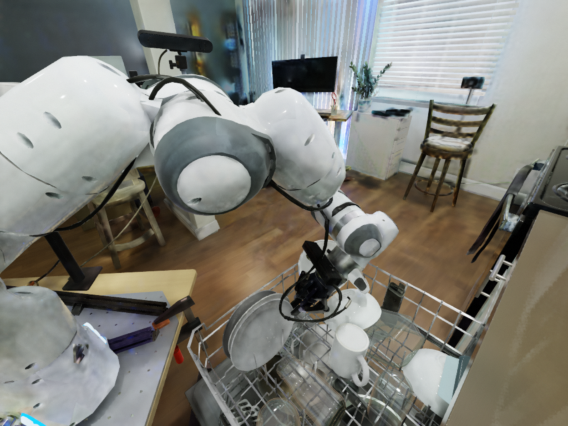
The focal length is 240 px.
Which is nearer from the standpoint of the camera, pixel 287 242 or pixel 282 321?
pixel 282 321

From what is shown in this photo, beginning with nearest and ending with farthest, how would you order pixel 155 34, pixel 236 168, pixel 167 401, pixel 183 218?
pixel 236 168
pixel 155 34
pixel 167 401
pixel 183 218

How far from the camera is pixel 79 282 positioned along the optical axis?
0.73 m

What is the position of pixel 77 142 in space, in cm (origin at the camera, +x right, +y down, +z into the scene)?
(-17.9, -6.1, 21.2)

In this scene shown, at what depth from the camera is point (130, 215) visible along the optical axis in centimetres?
204.1

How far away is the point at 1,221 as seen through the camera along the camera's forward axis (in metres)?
0.23

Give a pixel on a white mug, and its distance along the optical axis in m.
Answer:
(345,352), 0.573 m

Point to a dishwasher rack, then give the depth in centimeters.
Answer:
[341,384], 60.6 centimeters

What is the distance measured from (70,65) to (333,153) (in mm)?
283

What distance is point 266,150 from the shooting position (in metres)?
0.26

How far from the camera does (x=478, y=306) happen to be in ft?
2.97

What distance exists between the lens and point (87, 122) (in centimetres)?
20.8

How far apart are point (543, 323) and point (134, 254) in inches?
86.48

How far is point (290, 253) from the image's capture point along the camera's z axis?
74.55 inches

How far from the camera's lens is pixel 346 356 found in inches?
22.65

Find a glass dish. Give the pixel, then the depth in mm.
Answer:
(389, 340), 580 mm

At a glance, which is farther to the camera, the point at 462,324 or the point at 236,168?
the point at 462,324

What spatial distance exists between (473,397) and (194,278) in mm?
681

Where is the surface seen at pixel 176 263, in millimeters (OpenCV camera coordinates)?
(-797, 377, 1818)

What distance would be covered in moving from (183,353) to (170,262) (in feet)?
2.45
